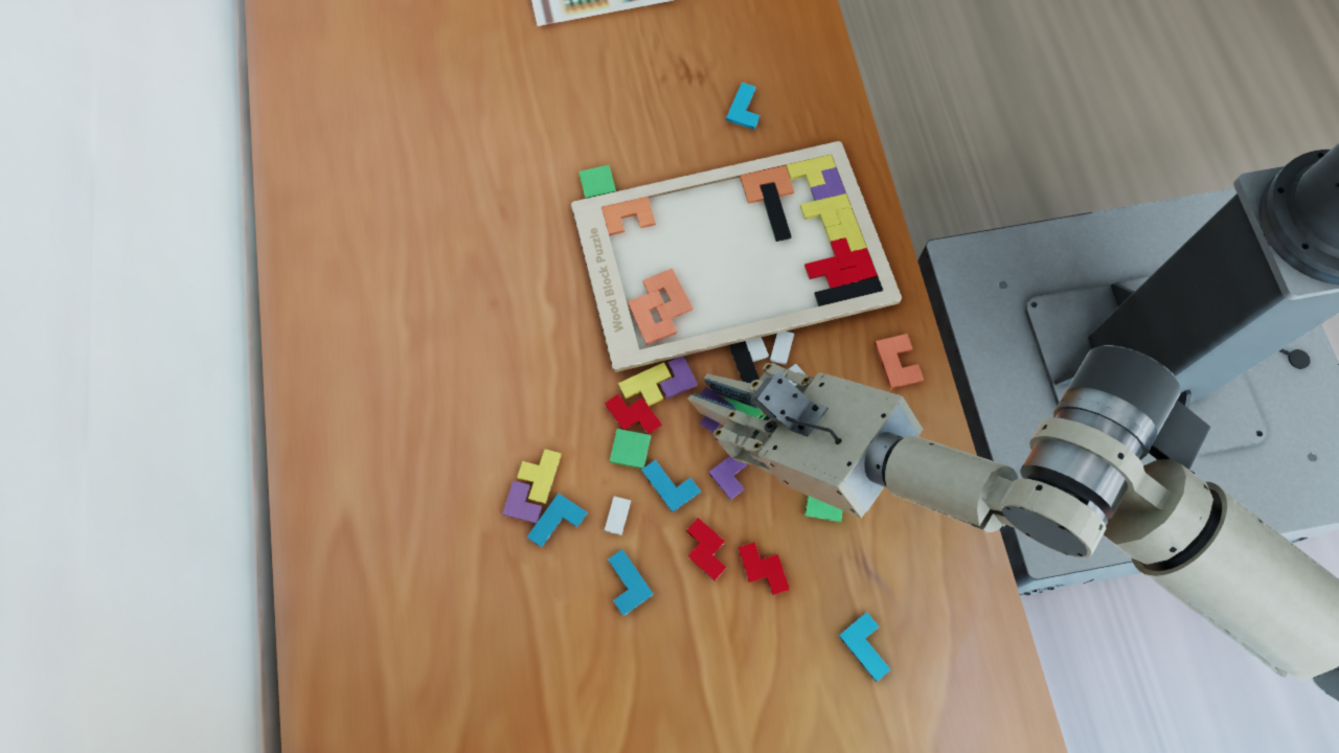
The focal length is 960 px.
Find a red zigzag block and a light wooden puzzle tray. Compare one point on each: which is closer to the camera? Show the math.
Red zigzag block: at (699, 553), depth ~ 78.9 cm
Light wooden puzzle tray: at (719, 286), depth ~ 87.2 cm
Depths: 78.9 < 87.2
Answer: red zigzag block
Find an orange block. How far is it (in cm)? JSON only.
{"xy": [620, 210], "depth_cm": 89.7}
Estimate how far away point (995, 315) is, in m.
1.344
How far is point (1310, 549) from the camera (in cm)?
151.6
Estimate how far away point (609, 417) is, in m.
0.836
